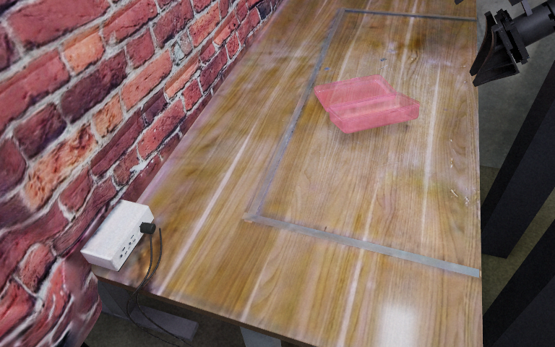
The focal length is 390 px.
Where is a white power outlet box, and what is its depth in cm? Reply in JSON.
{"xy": [113, 232], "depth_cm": 78.9}
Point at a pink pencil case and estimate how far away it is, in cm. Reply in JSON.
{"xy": [340, 99], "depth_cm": 112.2}
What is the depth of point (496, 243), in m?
1.67
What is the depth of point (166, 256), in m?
0.80
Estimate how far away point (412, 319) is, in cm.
68.1
